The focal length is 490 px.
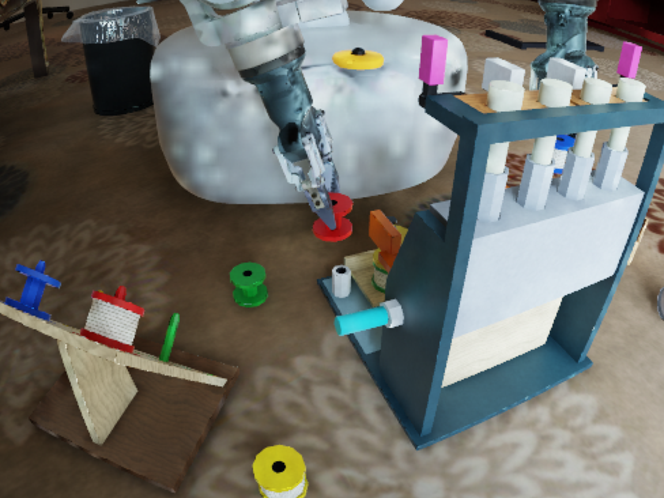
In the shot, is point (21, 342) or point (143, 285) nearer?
point (21, 342)

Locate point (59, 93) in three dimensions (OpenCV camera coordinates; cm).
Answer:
(-93.5, -50.6, 141.8)

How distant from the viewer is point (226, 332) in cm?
59.0

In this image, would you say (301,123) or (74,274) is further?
(74,274)

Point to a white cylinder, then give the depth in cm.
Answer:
(501, 101), 29.0 cm

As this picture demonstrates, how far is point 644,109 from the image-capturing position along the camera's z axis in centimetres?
31.4

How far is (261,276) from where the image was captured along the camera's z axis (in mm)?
617

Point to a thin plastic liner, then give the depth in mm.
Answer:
(85, 33), 1064 mm

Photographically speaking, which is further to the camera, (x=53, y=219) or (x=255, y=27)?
(x=53, y=219)

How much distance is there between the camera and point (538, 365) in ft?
1.721

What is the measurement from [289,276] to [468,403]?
30.4 centimetres

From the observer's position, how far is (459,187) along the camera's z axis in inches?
11.81

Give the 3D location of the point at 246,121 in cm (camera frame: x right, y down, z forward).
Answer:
(-11.7, -17.0, 63.8)

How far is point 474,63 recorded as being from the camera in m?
1.650

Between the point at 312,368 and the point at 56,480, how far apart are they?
0.314 meters

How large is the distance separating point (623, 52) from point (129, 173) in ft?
2.908

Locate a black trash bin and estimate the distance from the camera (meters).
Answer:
[112,75], 1.139 meters

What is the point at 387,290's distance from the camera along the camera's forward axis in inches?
17.88

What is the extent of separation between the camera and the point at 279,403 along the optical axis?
1.659 ft

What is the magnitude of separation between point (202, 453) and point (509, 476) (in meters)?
0.305

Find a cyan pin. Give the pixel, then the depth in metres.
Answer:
(378,317), 0.427 metres
